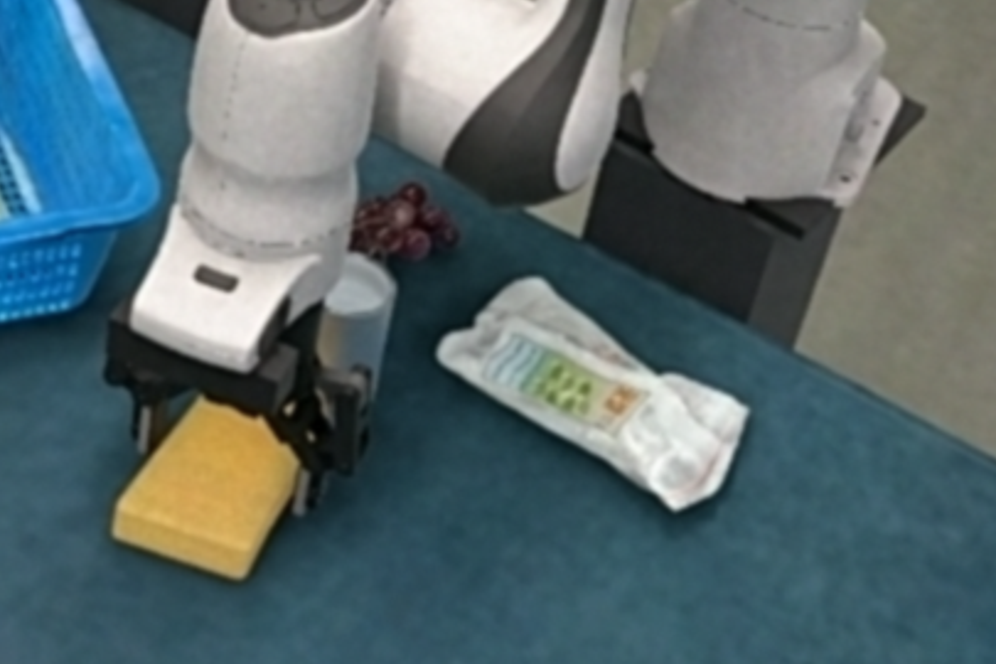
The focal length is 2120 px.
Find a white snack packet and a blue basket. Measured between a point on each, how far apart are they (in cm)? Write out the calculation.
White snack packet: pixel (675, 441), depth ≈ 122.9 cm
Blue basket: pixel (55, 77), depth ≈ 135.0 cm
Difference across the image ≈ 43.5 cm
Depth difference = 135.0 - 122.9 = 12.1 cm
Total distance = √(difference across the image² + depth difference²) = √(43.5² + 12.1²) = 45.2 cm
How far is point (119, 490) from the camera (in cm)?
117.3
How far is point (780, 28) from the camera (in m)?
1.409
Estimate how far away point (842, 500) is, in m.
1.260
